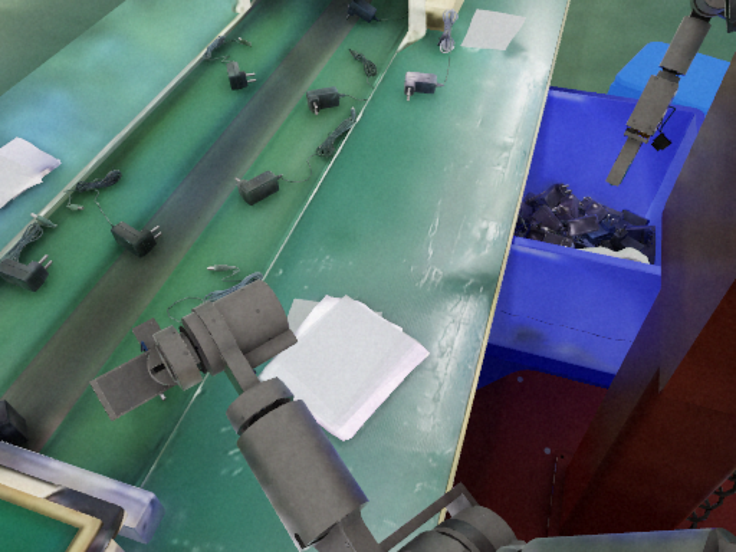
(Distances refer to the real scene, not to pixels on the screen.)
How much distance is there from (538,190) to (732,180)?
1.068m

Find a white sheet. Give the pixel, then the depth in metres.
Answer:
[498, 29], 1.389 metres

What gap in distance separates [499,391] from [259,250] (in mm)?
569

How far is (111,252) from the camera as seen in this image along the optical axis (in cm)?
96.0

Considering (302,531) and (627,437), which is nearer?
(302,531)

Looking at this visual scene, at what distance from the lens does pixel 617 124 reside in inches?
53.38

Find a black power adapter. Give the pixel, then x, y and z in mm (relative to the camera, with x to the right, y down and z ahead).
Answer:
[246,191], at (-201, -139, 1002)

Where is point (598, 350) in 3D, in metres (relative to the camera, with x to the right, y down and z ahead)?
(0.458, 0.147, 1.202)

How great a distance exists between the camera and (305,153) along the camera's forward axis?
112.1 centimetres

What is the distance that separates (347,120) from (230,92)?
28.1 centimetres

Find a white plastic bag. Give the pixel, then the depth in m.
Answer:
[350,339], 0.800 m

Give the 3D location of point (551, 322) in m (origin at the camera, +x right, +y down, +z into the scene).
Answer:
(0.358, 0.091, 1.185)

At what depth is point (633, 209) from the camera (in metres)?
1.494

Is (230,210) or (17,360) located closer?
(17,360)

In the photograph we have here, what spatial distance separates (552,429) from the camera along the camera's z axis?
1.151 metres

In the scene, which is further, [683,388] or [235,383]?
[683,388]

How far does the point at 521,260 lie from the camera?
108.3 centimetres

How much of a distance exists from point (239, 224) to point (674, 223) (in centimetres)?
64.3

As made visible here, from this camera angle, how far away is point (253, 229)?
98.9 cm

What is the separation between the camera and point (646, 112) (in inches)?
37.65
